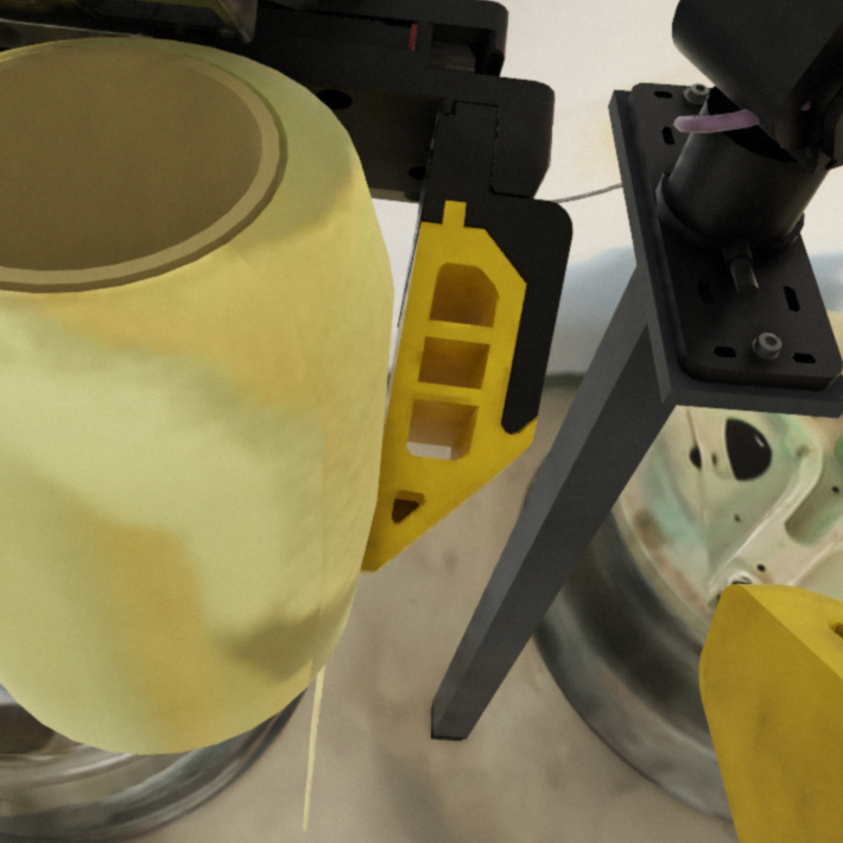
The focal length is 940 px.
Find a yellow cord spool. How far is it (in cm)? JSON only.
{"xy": [206, 404], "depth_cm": 9.7}
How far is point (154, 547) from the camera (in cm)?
10.7
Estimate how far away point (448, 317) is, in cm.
18.4
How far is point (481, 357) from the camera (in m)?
0.167
